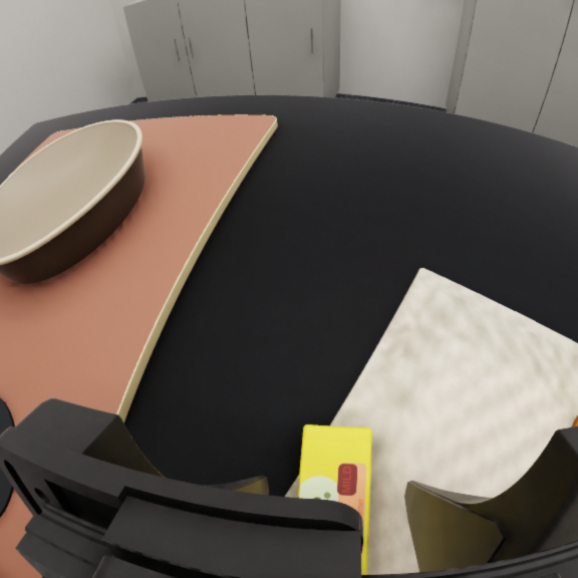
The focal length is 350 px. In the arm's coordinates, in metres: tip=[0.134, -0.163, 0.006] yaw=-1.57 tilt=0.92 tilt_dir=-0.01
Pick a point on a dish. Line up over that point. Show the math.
Dish: at (52, 223)
Spot straight below the gripper: (336, 489)
Gap right in the image: about -0.259 m
Gap up in the image: about 0.165 m
Image right, in the arm's axes = (cos(yaw), sin(yaw)) = (cos(-1.57), sin(-1.57)) = (0.001, -1.000)
Image up, in the arm's axes = (-sin(yaw), cos(yaw)) = (1.000, 0.001)
Move = gap right * image right + gap up * image up = -0.259 * (0.001, -1.000) + 0.165 * (1.000, 0.001) = (0.165, 0.259) m
Goal = tip + move = (0.134, -0.163) + (0.165, 0.259) = (0.299, 0.096) m
Distance to move = sqrt(0.165^2 + 0.259^2) = 0.307 m
Already lined up (within 0.02 m)? 0.307 >= 0.02, so no
